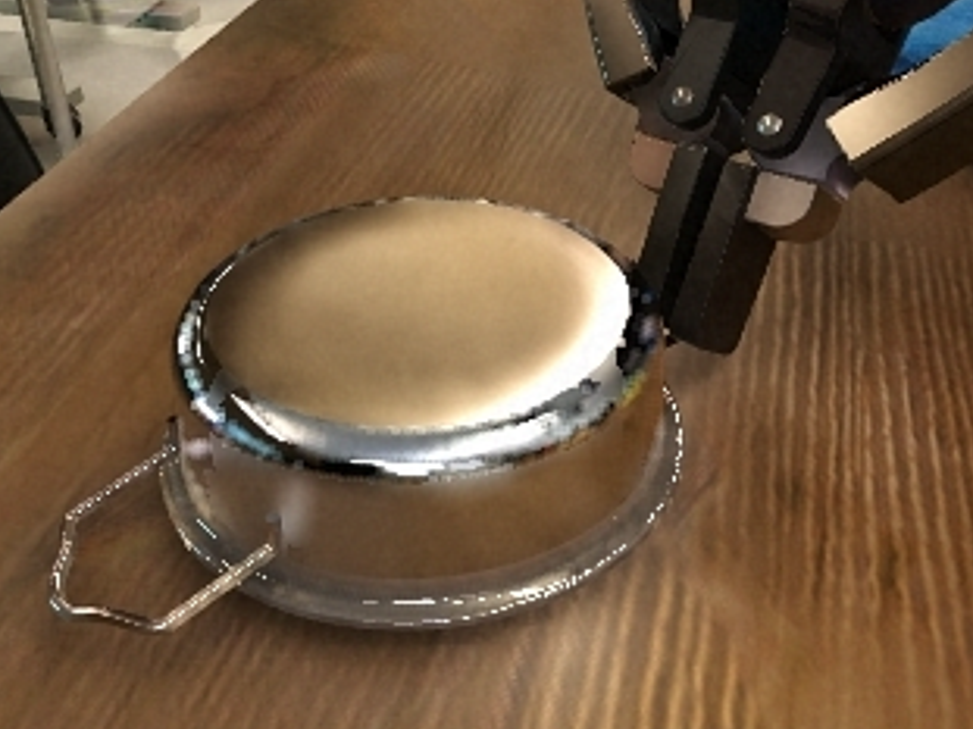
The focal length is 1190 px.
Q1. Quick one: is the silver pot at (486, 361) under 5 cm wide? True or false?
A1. False

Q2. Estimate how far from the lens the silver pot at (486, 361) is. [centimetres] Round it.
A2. 20 cm

